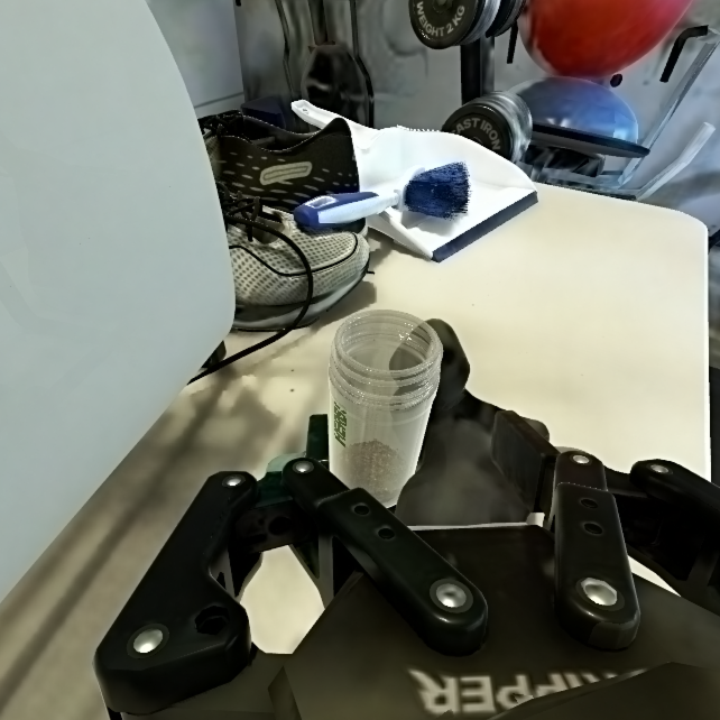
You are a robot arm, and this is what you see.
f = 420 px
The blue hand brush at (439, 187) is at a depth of 17.4 inches.
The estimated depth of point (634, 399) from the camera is 11.7 inches.
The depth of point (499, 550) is 3.4 inches.
